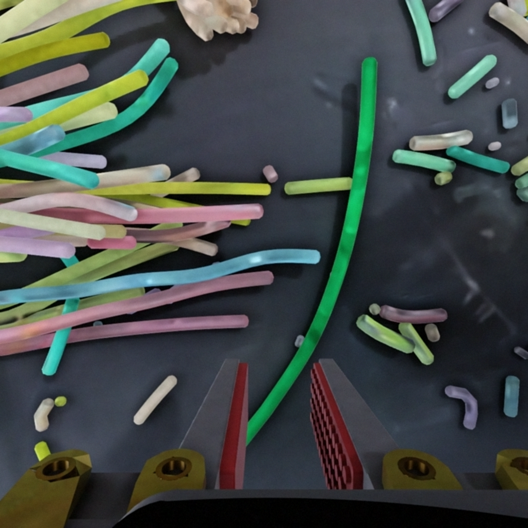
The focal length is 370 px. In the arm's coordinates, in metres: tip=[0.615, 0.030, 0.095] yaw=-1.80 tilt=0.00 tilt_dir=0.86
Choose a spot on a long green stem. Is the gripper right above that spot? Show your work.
Long green stem: at (337, 278)
Where the gripper would land: (274, 332)
Error right in the picture: about 0.032 m
Error up in the picture: about 0.030 m
Picture right, in the arm's axes = (cos(yaw), sin(yaw)) = (cos(-1.80), sin(-1.80)) = (-0.227, -0.974)
Picture up, in the arm's axes = (-sin(yaw), cos(yaw)) = (0.974, -0.227)
Move = error right * picture right + error up * picture up = 0.032 * (-0.227, -0.974) + 0.030 * (0.974, -0.227) = (0.022, -0.038) m
New position = tip + move = (0.615, 0.030) + (0.022, -0.038) = (0.637, -0.008) m
Length of the move = sqrt(0.022^2 + (-0.038)^2) = 0.044 m
Lined up (within 0.02 m)? 0.044 >= 0.02, so no
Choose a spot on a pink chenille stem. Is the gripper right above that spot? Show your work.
Pink chenille stem: at (16, 331)
Where the gripper would land: (274, 332)
Error right in the picture: about -0.124 m
Error up in the picture: about 0.007 m
Picture right, in the arm's axes = (cos(yaw), sin(yaw)) = (cos(-1.80), sin(-1.80)) = (-0.227, -0.974)
Picture up, in the arm's axes = (-sin(yaw), cos(yaw)) = (0.974, -0.227)
Move = error right * picture right + error up * picture up = -0.124 * (-0.227, -0.974) + 0.007 * (0.974, -0.227) = (0.035, 0.119) m
New position = tip + move = (0.615, 0.030) + (0.035, 0.119) = (0.650, 0.149) m
Length of the move = sqrt(0.035^2 + 0.119^2) = 0.124 m
Lined up (within 0.02 m)? 0.124 >= 0.02, so no
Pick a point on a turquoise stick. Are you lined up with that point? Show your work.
Turquoise stick: at (60, 344)
Where the gripper would land: (274, 332)
Error right in the picture: about -0.107 m
Error up in the picture: about -0.001 m
Picture right, in the arm's axes = (cos(yaw), sin(yaw)) = (cos(-1.80), sin(-1.80)) = (-0.227, -0.974)
Picture up, in the arm's axes = (-sin(yaw), cos(yaw)) = (0.974, -0.227)
Move = error right * picture right + error up * picture up = -0.107 * (-0.227, -0.974) + (-0.001) * (0.974, -0.227) = (0.023, 0.104) m
New position = tip + move = (0.615, 0.030) + (0.023, 0.104) = (0.638, 0.134) m
Length of the move = sqrt(0.023^2 + 0.104^2) = 0.107 m
Lined up (within 0.02 m)? 0.107 >= 0.02, so no
